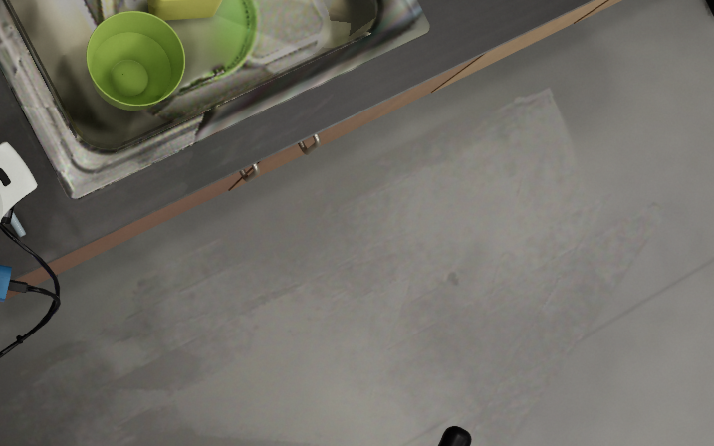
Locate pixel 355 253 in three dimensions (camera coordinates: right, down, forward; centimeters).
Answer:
(-0.4, 6.3, 283.9)

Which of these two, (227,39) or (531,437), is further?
(531,437)

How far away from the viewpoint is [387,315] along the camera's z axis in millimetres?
2839

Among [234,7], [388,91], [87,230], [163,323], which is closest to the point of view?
[87,230]

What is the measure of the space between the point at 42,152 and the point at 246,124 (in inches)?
10.98

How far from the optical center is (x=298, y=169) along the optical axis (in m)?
2.83

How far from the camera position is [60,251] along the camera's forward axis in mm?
1844

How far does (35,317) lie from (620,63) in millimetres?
1376

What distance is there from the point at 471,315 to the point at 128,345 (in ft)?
2.34

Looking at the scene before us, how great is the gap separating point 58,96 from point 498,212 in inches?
46.29

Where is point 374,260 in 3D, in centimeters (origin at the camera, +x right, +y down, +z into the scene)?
(3.8, 7.8, 284.7)

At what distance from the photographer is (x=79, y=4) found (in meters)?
2.06

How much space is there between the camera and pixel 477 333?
2.88 m

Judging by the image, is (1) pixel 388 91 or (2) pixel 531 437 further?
(2) pixel 531 437

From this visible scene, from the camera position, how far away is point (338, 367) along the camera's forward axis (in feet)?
9.19

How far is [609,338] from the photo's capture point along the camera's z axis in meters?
2.95

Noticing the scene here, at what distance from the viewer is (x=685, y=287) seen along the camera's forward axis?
118.67 inches
